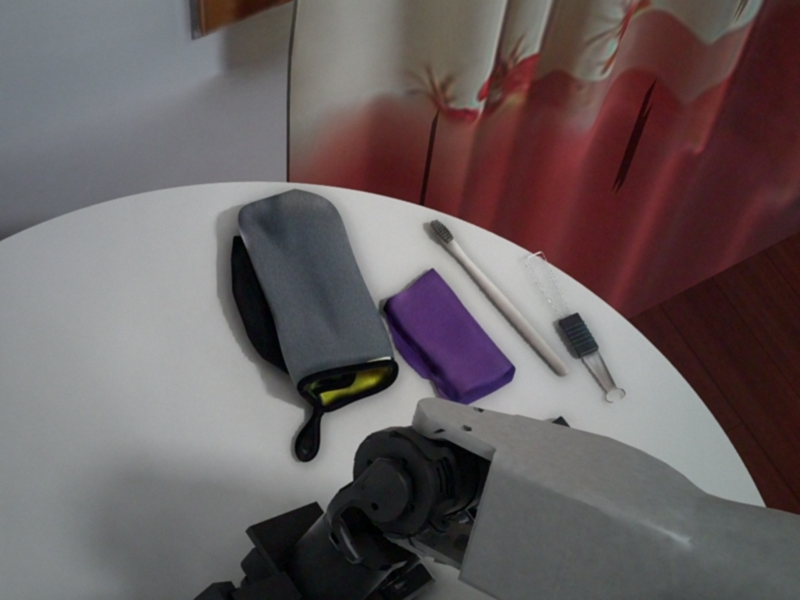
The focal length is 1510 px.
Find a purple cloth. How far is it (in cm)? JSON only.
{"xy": [438, 329], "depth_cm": 118.3}
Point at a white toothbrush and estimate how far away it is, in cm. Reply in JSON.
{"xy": [548, 353], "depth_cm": 118.6}
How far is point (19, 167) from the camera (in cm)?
136.4
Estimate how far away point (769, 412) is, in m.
2.008
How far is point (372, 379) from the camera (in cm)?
116.7
